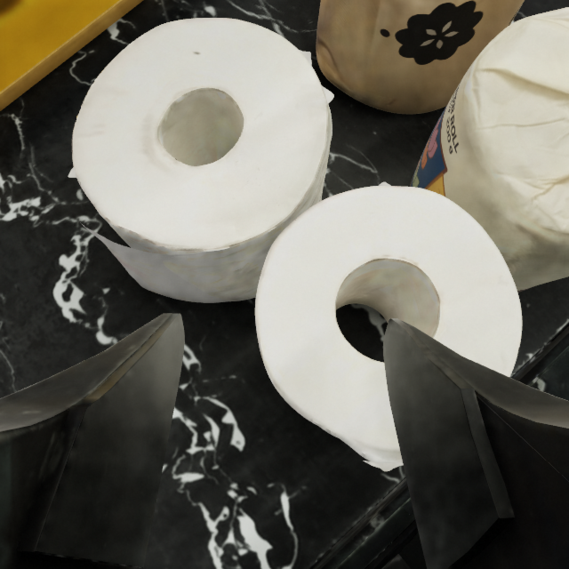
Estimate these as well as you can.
I want to know how far the surface at [48, 122] is from the camera.
approximately 32.8 centimetres
How far into the scene is the surface at [23, 430], counting from the camera?
approximately 6.5 centimetres
Depth reading at the surface at [180, 488]?
approximately 27.8 centimetres
Camera distance of the surface at [313, 454]?
approximately 28.1 centimetres
